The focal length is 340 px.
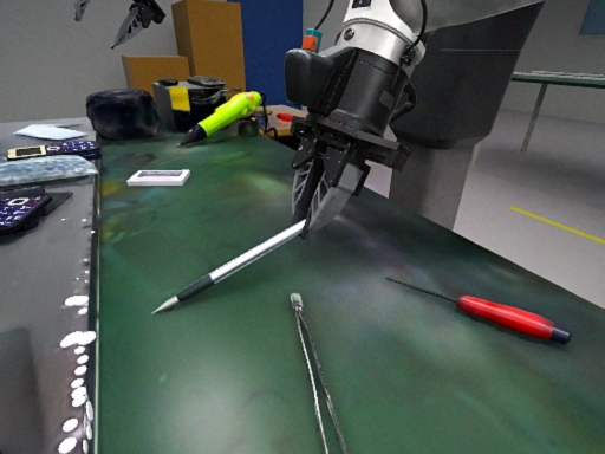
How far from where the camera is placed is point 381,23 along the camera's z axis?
0.269m

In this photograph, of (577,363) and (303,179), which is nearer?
(577,363)

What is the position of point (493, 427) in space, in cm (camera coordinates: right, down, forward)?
(11.2, 11.8, 19.7)

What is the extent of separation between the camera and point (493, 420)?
0.201 metres

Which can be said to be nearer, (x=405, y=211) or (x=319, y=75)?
(x=319, y=75)

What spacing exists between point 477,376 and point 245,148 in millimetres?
618

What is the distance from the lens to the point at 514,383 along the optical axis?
0.223 m

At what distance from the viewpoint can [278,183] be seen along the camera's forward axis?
542 millimetres

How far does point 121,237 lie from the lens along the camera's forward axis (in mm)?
387

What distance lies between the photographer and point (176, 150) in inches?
27.74

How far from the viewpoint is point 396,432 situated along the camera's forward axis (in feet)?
0.637

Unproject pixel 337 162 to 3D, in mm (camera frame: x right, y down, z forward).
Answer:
(30, -56, 293)

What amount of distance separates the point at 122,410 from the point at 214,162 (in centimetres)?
49.5

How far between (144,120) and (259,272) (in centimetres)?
59.2

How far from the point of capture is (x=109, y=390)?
0.706 feet

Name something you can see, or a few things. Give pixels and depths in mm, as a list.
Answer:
- flat white box [155,175]: 542 mm
- bubble wrap bag [12,176]: 432 mm
- dark blue keypad phone [12,216]: 335 mm
- white flat packet [51,133]: 684 mm
- green electric screwdriver [218,120]: 752 mm

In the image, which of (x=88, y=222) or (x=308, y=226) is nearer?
(x=308, y=226)

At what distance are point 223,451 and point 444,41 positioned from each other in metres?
0.517
